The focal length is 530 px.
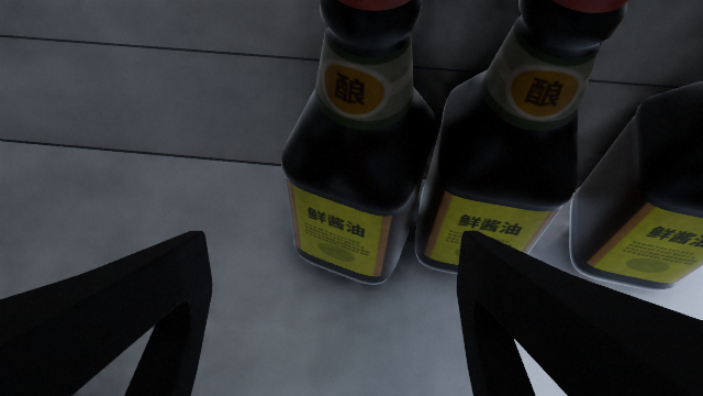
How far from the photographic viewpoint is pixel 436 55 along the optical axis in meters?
0.25

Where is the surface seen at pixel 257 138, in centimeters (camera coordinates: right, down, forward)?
(-5.7, -3.6, 32.2)

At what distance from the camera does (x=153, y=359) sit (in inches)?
3.51

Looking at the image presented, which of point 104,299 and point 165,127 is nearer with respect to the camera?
point 104,299

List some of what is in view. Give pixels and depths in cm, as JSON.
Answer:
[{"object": "dark square bottle", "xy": [356, 119], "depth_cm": 20.1}]

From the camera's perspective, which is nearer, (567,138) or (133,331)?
(133,331)

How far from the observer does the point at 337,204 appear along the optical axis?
0.774 feet

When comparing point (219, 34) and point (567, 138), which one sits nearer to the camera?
point (567, 138)

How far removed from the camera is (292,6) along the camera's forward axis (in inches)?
9.16

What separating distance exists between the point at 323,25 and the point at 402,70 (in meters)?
0.07

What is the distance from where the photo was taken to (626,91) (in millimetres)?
260

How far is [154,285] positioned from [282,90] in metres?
0.22

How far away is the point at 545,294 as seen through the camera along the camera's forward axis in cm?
6.2

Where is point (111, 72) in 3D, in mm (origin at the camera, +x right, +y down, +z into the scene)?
(-127, -67, 282)

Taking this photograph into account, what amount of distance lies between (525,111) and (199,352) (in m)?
0.15

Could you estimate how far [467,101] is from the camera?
22.8cm

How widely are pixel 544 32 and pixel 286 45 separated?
0.410ft

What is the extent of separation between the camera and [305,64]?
26.3cm
